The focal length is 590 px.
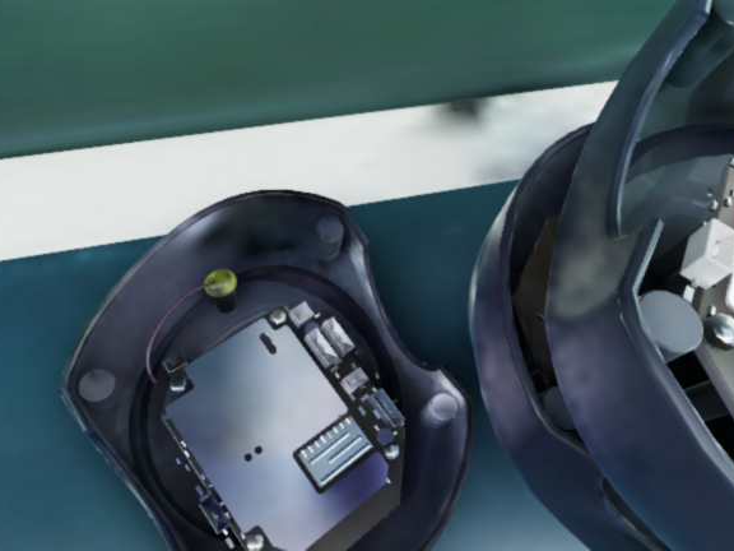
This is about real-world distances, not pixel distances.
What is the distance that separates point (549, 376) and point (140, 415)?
10.9cm

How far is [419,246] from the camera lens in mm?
212

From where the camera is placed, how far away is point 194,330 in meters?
0.169

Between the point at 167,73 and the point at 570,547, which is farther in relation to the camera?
the point at 167,73

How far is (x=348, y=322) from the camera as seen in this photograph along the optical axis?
185 mm

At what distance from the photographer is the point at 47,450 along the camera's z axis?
16.3cm

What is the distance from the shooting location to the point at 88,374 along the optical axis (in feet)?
0.443

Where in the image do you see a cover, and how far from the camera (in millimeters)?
(223,443), 139 millimeters

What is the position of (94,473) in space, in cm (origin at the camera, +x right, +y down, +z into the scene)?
(-7.8, 5.7, 16.2)

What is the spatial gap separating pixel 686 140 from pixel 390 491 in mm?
102

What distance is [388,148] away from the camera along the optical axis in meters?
0.226

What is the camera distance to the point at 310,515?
0.138 metres

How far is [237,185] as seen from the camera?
20.8 cm

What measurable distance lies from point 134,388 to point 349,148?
0.387 ft

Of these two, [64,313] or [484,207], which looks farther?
[484,207]

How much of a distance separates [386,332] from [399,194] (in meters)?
0.067

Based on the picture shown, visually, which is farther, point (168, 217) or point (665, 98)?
point (168, 217)

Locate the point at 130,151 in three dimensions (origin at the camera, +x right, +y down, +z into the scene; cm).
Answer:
(-8.6, -4.5, 20.6)
